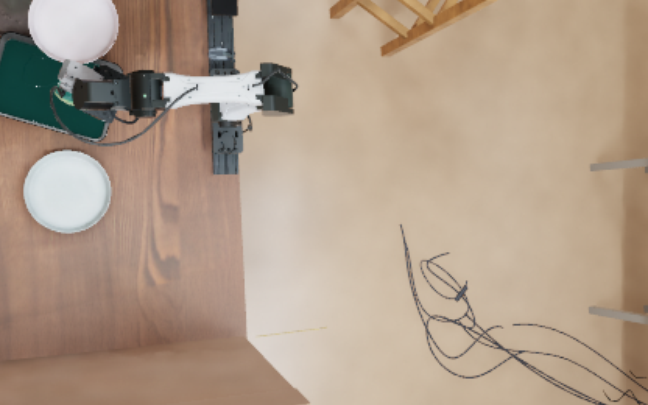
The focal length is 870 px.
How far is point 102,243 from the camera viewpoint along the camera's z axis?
204.3 cm

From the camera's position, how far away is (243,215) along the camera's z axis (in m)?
2.905

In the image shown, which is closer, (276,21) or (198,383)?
(198,383)

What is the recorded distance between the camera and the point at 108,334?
6.704ft

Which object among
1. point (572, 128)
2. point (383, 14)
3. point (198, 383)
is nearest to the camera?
point (198, 383)

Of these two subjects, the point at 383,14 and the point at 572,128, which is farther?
the point at 572,128

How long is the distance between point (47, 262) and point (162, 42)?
57.2 centimetres

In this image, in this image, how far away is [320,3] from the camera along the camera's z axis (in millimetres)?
2987

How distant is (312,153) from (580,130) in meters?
1.052

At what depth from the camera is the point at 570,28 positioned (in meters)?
3.245

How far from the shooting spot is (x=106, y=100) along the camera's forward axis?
64.76 inches

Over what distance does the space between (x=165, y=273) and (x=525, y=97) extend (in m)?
1.671

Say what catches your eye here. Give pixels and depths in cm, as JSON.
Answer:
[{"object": "white plate", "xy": [58, 207], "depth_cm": 201.3}]

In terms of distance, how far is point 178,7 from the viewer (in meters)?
2.099

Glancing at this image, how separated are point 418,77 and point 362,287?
76.8 cm

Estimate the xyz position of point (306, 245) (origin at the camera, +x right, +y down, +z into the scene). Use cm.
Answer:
(-5.5, 14.4, 295.9)

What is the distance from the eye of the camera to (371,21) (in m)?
3.035

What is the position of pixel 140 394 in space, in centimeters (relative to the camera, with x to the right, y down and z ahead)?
(-30.7, 32.7, 150.3)
